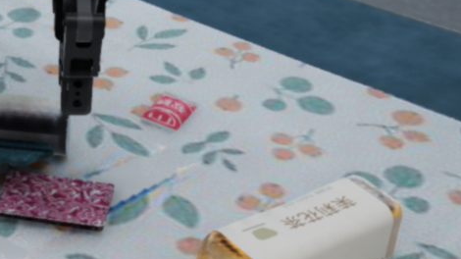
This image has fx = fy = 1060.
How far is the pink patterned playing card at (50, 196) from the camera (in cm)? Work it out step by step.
Real span: about 8.6 cm
Endpoints: (1, 190), (108, 205)
Span in pixels = sqrt((108 - 1)^2 + (205 - 190)^2) = 108 px
Distance = focal length * real span / span in pixels = 1060 * 8.6 / 108 = 84.4 cm
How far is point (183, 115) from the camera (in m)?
0.949
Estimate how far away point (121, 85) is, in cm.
99.6
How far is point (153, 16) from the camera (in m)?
1.117
